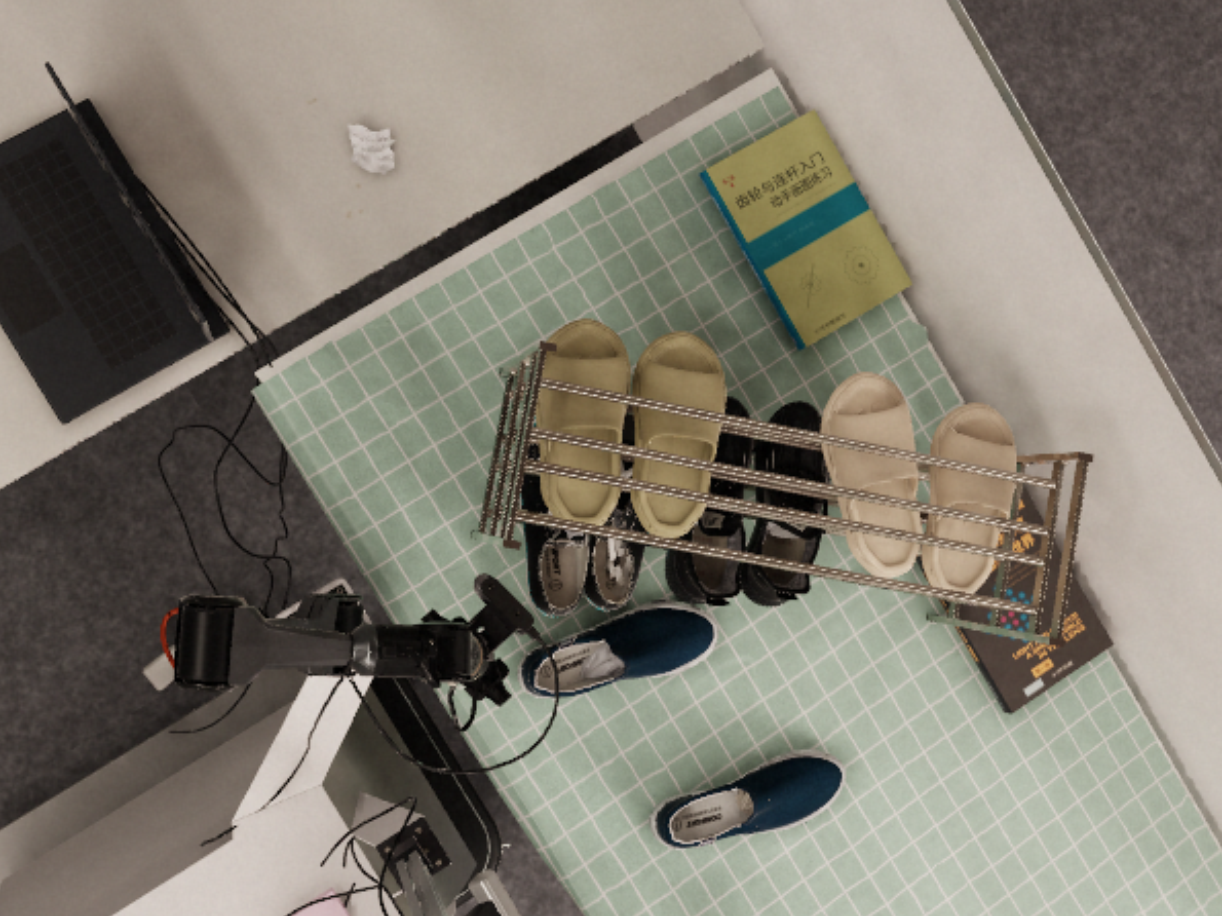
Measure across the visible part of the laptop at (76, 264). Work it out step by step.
Physical size ≈ 34.2 cm
Endpoints: (1, 141), (147, 379)
Size in the image = √((147 − 1)² + (379 − 141)²) = 279 px
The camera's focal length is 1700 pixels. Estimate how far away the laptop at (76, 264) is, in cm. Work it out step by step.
Depth = focal length × physical size / size in the image = 1700 × 34.2 / 279 = 208.4 cm
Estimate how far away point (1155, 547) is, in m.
2.126
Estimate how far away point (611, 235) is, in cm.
226.4
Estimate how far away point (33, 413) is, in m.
2.107
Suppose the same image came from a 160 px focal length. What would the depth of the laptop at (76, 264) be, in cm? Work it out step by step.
Depth = focal length × physical size / size in the image = 160 × 34.2 / 279 = 19.6 cm
